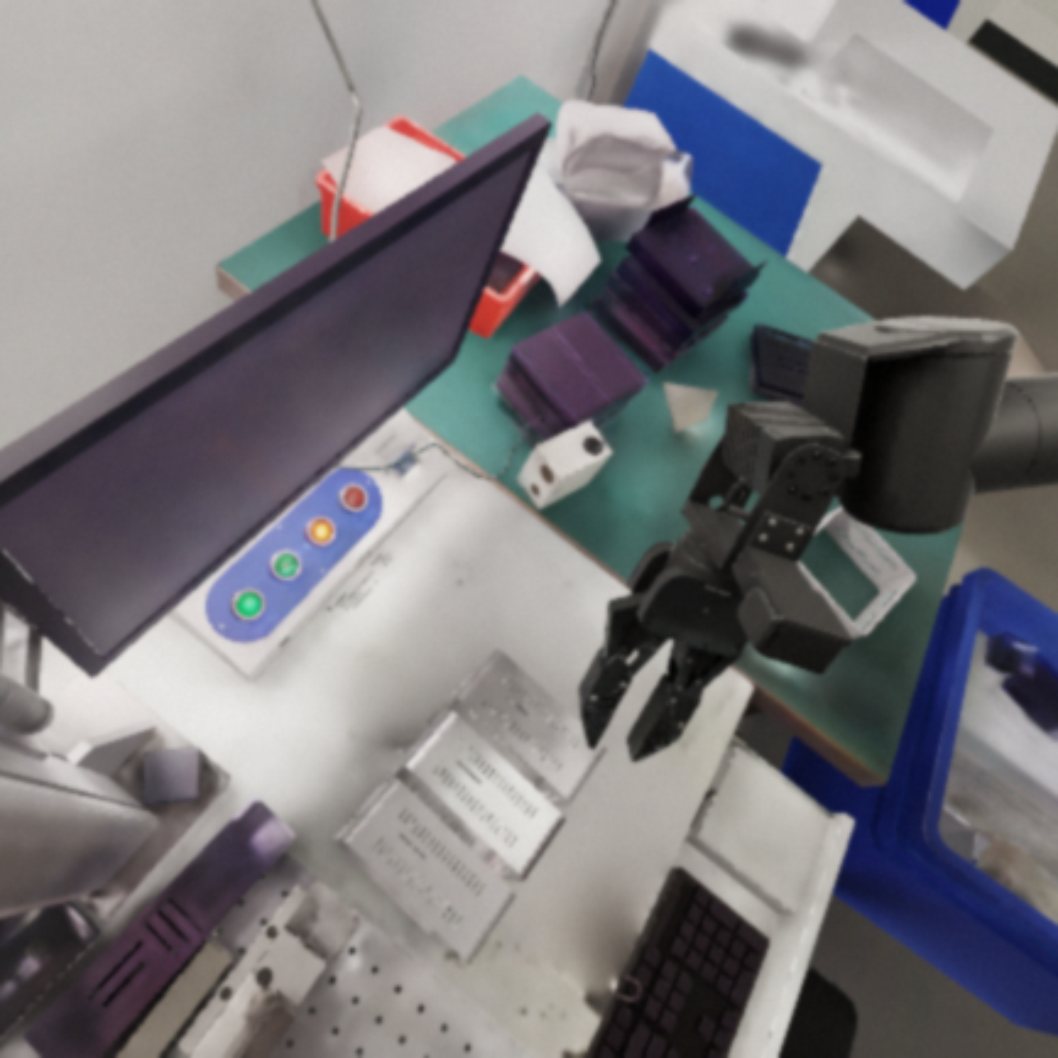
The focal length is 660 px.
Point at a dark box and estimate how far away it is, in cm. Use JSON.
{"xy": [669, 231], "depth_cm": 89.3}
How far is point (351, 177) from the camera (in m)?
0.857
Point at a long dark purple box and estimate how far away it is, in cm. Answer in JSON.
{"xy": [248, 851], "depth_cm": 54.9}
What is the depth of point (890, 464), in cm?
40.5
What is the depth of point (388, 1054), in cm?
53.9
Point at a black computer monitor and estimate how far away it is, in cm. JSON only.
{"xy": [89, 488], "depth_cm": 30.9}
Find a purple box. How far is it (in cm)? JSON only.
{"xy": [564, 363], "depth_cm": 79.5}
